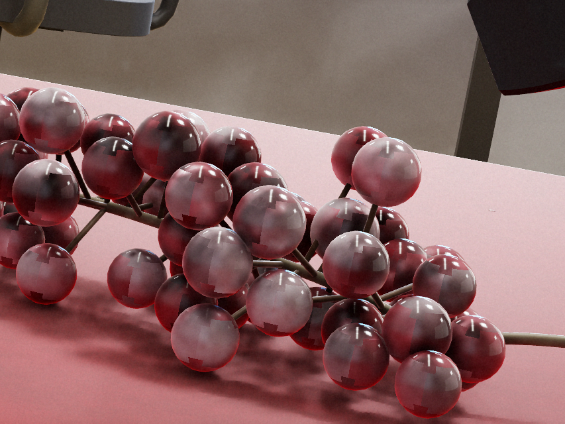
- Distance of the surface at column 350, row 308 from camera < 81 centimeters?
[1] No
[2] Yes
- [2] Yes
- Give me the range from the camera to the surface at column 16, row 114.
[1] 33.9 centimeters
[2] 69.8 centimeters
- [2] 69.8 centimeters
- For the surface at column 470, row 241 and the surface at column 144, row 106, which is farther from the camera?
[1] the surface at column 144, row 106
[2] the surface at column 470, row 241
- [1] the surface at column 144, row 106
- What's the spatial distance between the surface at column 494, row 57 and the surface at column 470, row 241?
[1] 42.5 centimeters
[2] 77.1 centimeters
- [1] 42.5 centimeters
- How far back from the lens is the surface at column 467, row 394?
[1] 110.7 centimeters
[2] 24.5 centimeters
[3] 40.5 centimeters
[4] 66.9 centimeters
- [4] 66.9 centimeters
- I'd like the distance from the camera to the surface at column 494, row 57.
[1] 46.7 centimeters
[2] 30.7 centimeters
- [1] 46.7 centimeters
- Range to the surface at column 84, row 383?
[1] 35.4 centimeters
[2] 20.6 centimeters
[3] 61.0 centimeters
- [3] 61.0 centimeters
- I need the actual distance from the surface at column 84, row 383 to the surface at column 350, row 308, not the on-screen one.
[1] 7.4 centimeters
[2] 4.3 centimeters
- [1] 7.4 centimeters
